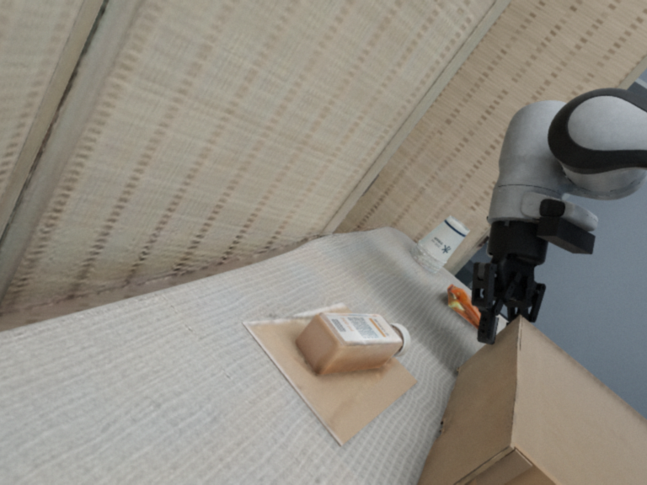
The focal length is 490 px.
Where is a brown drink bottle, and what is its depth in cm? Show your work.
Pixel: (318, 341)
Endpoints: (349, 313), (349, 371)
Apparent size = 371 − 313 = 58 px
Real size ≈ 6.2 cm
Depth = focal length × real size ÷ apparent size = 490 × 6.2 ÷ 58 = 52.4 cm
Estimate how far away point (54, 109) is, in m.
0.460
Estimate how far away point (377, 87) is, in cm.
66.3
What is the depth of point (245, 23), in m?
0.507
